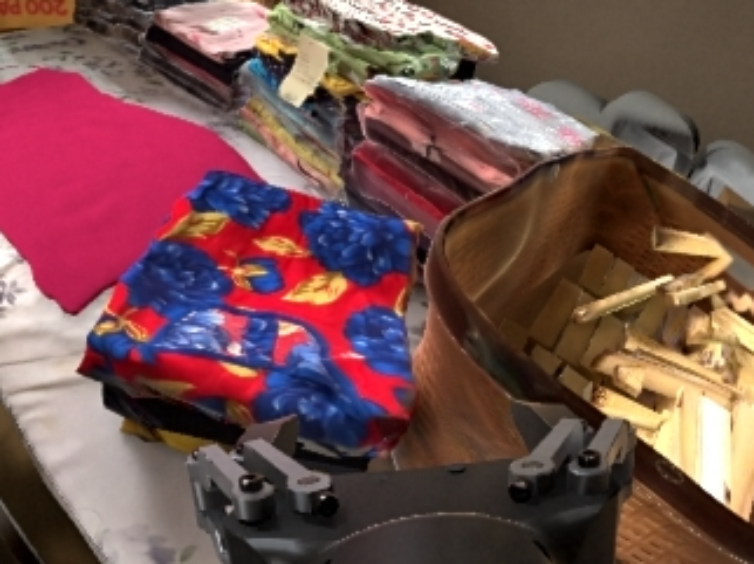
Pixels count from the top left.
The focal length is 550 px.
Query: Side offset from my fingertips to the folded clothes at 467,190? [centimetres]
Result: 8.4 cm right
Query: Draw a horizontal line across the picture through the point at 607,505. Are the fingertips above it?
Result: yes
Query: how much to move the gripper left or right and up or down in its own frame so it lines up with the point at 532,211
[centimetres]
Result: 14.3 cm right, then 10.7 cm up
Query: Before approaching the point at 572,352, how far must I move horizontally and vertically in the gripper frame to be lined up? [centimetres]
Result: 17.9 cm right, then 3.2 cm down
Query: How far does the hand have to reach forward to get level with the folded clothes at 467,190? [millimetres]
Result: 358 mm
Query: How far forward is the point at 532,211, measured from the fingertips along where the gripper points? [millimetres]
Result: 308 mm
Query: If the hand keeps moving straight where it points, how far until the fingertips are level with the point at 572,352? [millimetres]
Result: 282 mm
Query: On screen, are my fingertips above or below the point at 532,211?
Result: below
